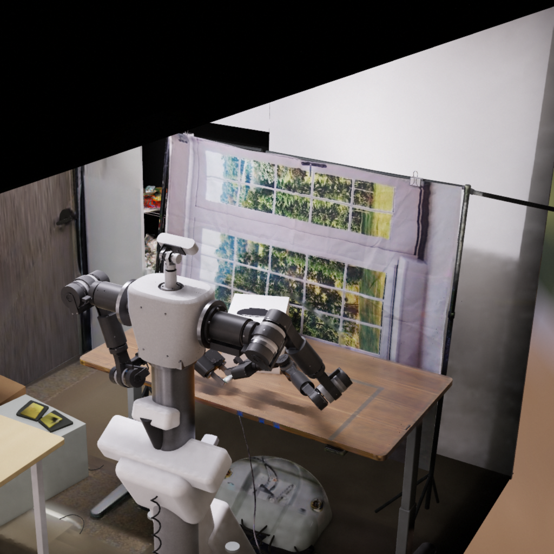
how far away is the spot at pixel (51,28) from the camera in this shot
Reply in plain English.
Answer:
The spot at pixel (51,28) lies at roughly 2.69 m from the camera.
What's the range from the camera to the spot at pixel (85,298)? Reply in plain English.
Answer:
Looking through the camera, the spot at pixel (85,298) is about 3.63 m away.
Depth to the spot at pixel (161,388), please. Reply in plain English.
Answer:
Seen from the camera, the spot at pixel (161,388) lies at a depth of 3.57 m.
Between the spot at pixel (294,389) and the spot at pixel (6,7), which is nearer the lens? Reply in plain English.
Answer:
For the spot at pixel (6,7) versus the spot at pixel (294,389), closer to the camera is the spot at pixel (6,7).
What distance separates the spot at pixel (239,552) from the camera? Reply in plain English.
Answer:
In this image, the depth of the spot at pixel (239,552) is roughly 4.24 m.
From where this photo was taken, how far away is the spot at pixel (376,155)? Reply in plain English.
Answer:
The camera is separated from the spot at pixel (376,155) by 4.91 m.
